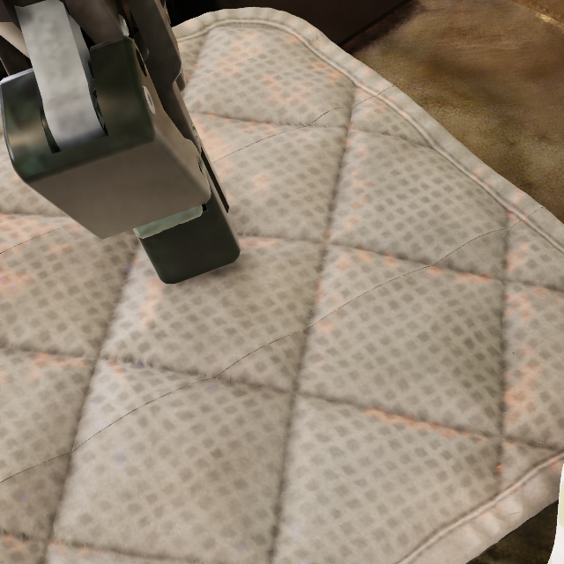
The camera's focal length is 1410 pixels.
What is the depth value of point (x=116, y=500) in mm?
Approximately 312 mm.
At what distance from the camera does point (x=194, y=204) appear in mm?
Approximately 305 mm.
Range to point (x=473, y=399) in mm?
Approximately 342 mm.
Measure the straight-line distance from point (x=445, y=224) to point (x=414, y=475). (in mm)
Approximately 84 mm.
